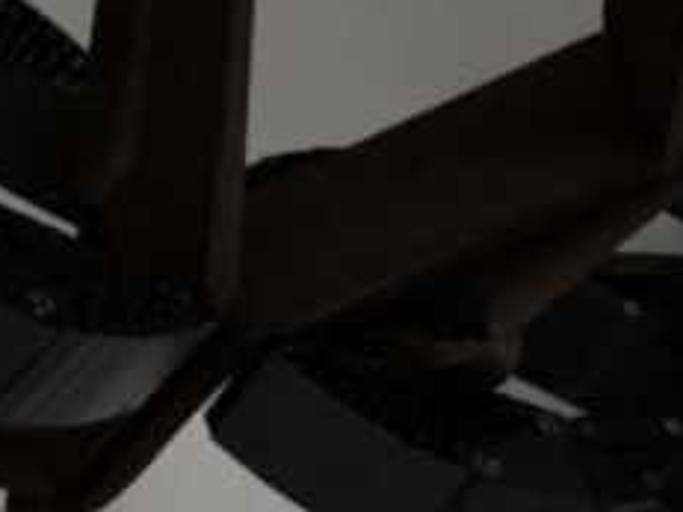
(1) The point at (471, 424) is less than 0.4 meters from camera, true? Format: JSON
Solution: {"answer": false}
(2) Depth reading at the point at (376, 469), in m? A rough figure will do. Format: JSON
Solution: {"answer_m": 0.56}
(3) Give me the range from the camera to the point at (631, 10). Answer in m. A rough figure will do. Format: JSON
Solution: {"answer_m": 0.53}
